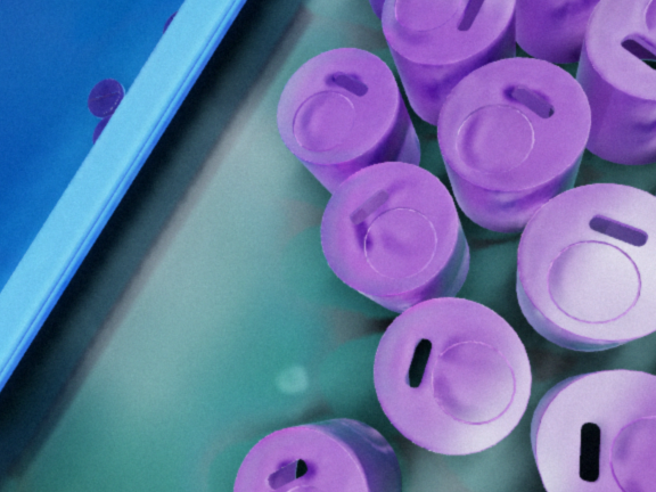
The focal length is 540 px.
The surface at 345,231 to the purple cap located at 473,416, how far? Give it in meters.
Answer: 0.042m
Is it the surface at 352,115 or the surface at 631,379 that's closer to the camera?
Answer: The surface at 631,379
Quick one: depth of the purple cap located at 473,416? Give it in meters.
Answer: 0.092m
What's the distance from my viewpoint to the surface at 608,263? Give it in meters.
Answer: 0.091m
